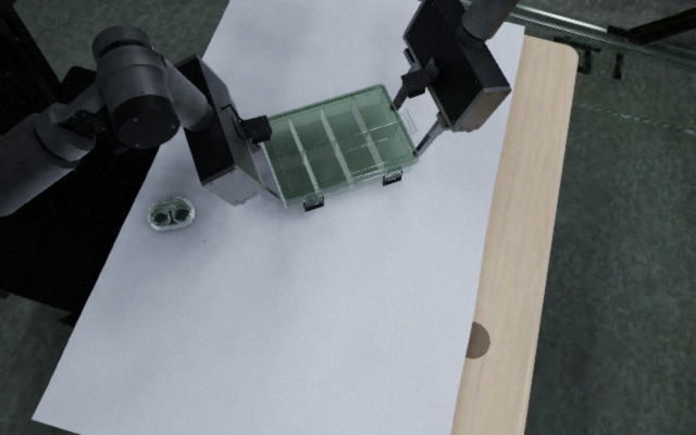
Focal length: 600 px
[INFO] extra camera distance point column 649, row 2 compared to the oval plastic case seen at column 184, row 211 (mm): 1083
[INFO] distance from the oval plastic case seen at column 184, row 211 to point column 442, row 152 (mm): 385
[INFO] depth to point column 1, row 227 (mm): 1146
